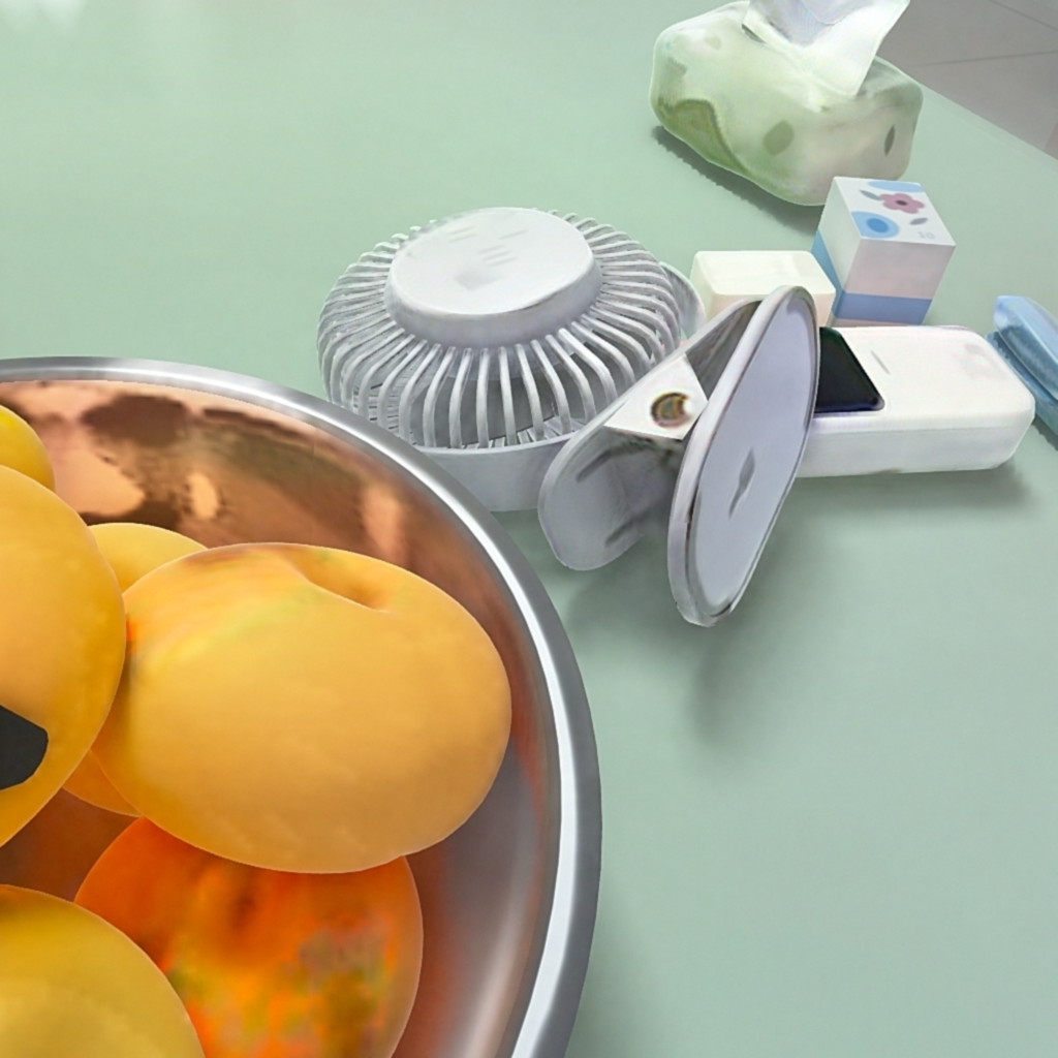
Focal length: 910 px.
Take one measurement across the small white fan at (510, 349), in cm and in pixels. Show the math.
True size ≈ 19.4 cm
Edges: (343, 275), (795, 476)
Apparent size = √((795 - 343)² + (476 - 275)²) = 495 px
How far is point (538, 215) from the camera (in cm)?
36.1
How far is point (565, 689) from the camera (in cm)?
19.5
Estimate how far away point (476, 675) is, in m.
0.18
